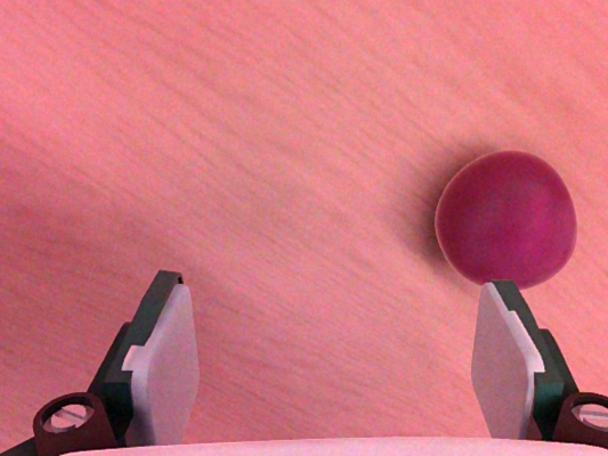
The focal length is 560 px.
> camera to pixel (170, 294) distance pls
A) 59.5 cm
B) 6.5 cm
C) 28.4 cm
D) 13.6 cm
D) 13.6 cm
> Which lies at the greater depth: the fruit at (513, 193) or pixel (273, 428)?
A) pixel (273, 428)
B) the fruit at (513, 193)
A) pixel (273, 428)
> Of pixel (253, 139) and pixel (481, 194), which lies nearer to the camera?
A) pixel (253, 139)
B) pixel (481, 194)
B) pixel (481, 194)
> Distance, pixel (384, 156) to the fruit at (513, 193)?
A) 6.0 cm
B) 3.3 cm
A) 6.0 cm
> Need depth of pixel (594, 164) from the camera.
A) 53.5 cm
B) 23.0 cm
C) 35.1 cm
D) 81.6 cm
B) 23.0 cm
